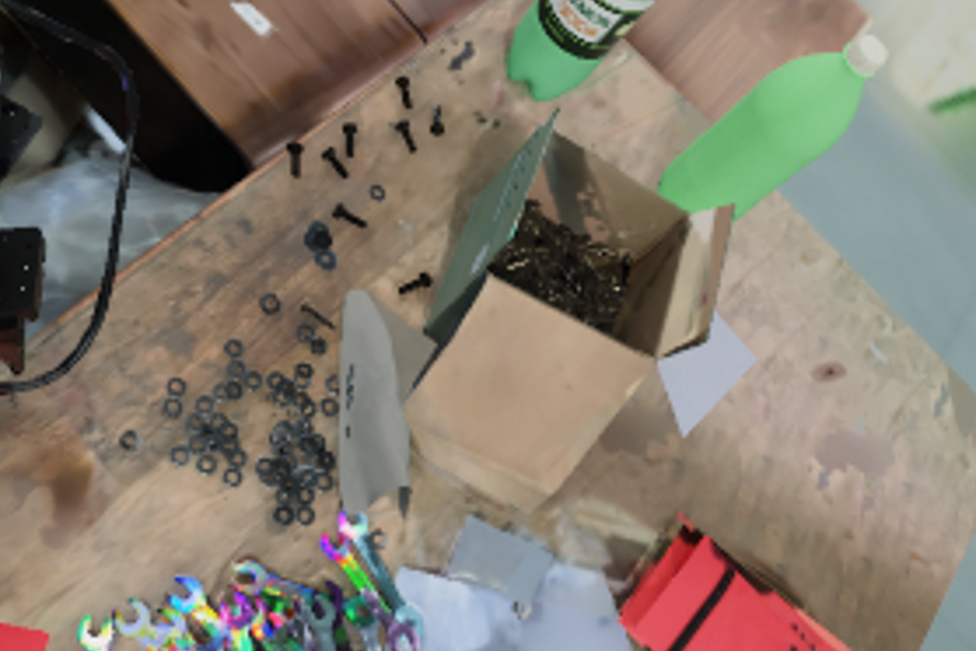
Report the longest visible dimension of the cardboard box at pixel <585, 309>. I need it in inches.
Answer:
11.9 inches
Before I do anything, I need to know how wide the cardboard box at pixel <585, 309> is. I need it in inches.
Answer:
7.9 inches
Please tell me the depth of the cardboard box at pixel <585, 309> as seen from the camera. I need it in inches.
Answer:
38.3 inches
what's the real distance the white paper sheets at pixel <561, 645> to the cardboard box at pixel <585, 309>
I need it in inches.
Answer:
11.5 inches
